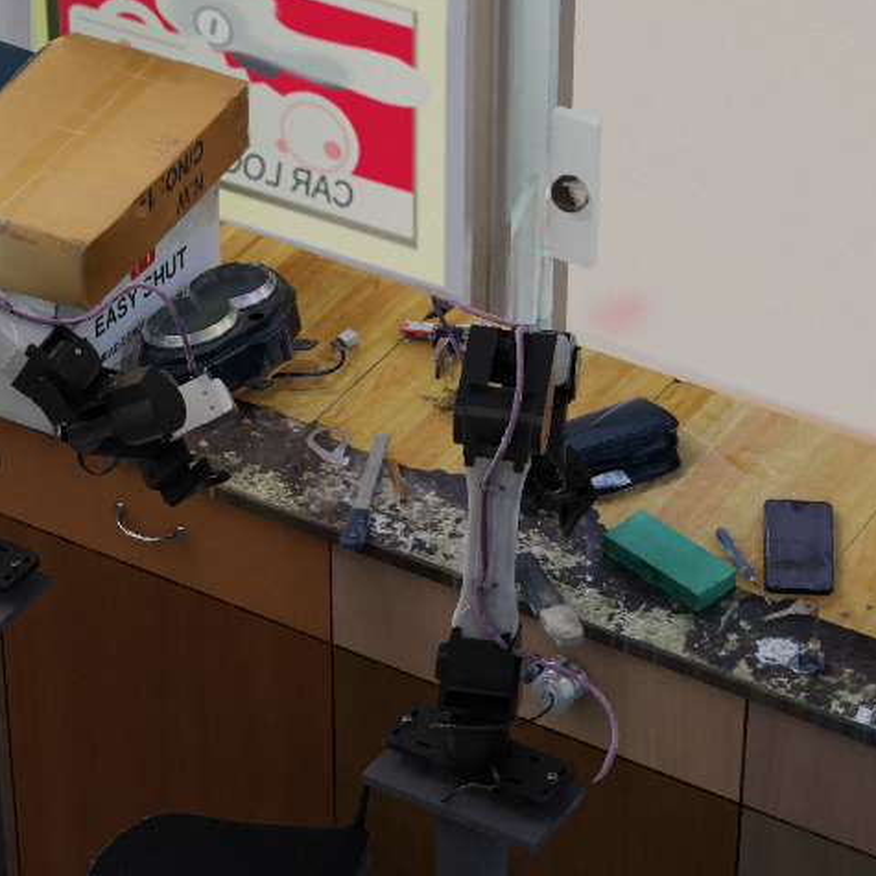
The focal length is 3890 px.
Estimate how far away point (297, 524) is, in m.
4.436
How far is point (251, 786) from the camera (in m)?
4.732
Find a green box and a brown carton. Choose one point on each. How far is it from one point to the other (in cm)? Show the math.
Green box: pixel (707, 580), depth ~ 430.4 cm
Brown carton: pixel (117, 144), depth ~ 451.2 cm
Gap in the image plane ~ 84.0 cm
Depth gap = 451.2 - 430.4 = 20.8 cm
Straight-line distance = sqrt(gap in the image plane**2 + depth gap**2) = sqrt(84.0**2 + 20.8**2) = 86.5 cm
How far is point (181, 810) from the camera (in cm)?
482.3
